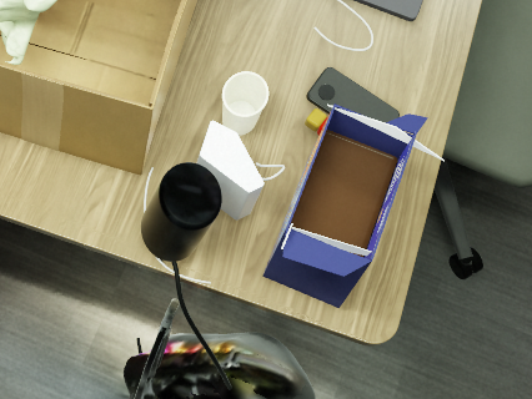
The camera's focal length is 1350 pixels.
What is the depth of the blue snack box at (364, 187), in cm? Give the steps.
Actual size ≈ 31.2 cm
Opposite edges: (321, 300), (390, 121)
Size in the image = √((390 − 321)² + (300 − 121)²) = 192 px
Depth = focal length × actual size ÷ size in the image = 1350 × 31.2 ÷ 192 = 219.4 cm
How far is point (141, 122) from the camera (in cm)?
207.1
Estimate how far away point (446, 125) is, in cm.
231.7
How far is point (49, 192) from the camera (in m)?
2.23
